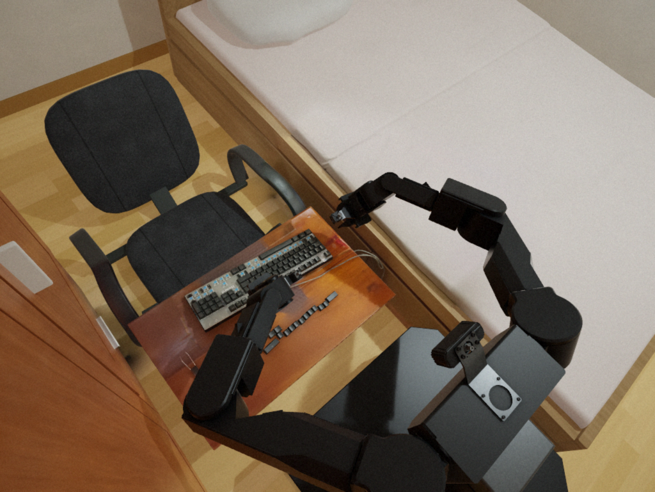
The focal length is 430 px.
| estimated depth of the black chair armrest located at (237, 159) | 169cm |
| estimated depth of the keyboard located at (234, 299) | 123cm |
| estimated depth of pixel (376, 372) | 125cm |
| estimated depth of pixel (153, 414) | 106cm |
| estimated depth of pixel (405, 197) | 113cm |
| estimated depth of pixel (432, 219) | 113cm |
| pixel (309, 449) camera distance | 69cm |
